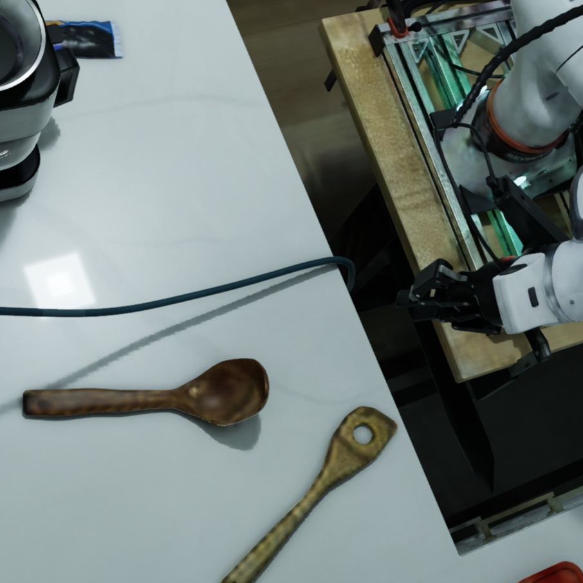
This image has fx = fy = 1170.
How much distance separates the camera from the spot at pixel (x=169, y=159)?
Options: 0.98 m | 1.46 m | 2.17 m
1.46 m
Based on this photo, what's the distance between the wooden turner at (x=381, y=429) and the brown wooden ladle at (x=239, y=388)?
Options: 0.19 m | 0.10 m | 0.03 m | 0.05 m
0.19 m
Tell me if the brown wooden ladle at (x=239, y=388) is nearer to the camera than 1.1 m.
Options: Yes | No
No
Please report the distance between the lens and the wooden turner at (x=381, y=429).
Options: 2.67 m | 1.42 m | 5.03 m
1.42 m
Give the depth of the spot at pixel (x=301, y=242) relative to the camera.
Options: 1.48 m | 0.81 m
1.48 m
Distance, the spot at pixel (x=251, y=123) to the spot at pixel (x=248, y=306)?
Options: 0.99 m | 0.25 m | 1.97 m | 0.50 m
0.25 m
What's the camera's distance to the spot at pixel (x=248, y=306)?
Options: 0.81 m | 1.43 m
1.43 m
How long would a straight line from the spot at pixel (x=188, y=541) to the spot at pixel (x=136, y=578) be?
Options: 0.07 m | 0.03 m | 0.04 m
0.07 m
